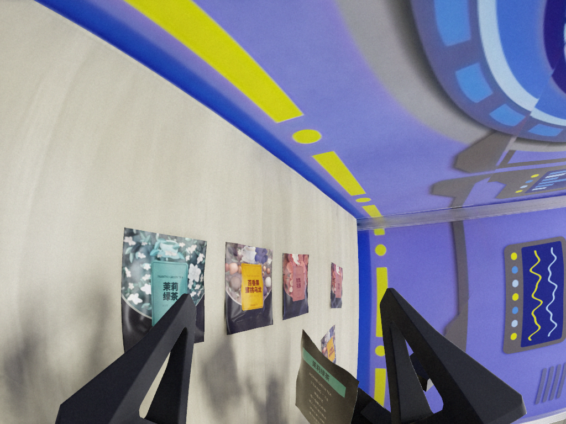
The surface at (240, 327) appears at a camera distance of 0.246 m.
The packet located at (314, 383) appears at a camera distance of 0.173 m.
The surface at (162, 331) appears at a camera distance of 0.081 m.
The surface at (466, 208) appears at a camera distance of 0.618 m.
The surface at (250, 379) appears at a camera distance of 0.249 m.
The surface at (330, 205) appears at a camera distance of 0.550 m.
